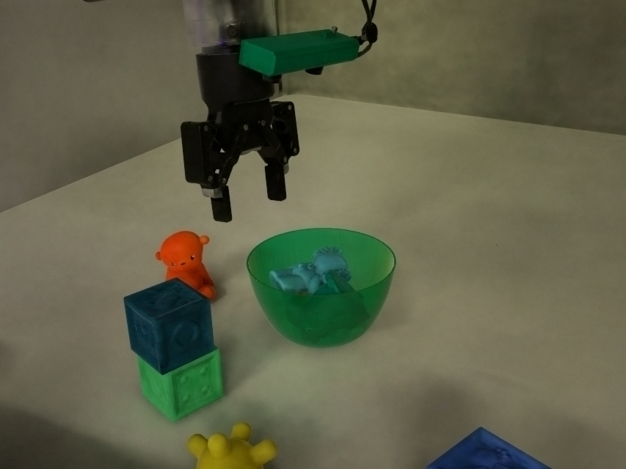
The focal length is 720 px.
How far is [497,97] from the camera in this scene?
4.780 ft

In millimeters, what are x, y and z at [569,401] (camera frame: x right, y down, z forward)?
(232, 151, 645)

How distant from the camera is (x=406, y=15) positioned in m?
1.489

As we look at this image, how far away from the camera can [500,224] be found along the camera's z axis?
99.7 centimetres

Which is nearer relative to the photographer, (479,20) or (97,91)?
(97,91)

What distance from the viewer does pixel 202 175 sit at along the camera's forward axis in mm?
680

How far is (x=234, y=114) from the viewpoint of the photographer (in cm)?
70.5

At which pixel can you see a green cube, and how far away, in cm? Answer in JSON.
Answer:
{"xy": [194, 396], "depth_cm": 63.9}

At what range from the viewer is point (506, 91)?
4.737ft

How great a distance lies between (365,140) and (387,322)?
2.115 feet

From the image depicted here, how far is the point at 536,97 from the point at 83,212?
89.0 centimetres

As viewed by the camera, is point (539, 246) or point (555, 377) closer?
point (555, 377)

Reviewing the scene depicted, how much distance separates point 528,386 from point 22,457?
447 millimetres

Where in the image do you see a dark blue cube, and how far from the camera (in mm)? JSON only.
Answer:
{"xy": [169, 328], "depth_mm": 596}

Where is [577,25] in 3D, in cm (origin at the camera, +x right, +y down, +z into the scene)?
(49.3, -39.0, 132.8)

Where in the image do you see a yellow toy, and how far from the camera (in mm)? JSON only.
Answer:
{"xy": [212, 458], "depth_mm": 515}

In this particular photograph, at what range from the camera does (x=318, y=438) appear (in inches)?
23.95

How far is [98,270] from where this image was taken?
2.944 feet

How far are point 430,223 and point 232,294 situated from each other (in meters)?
0.320

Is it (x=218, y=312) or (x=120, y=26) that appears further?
(x=120, y=26)
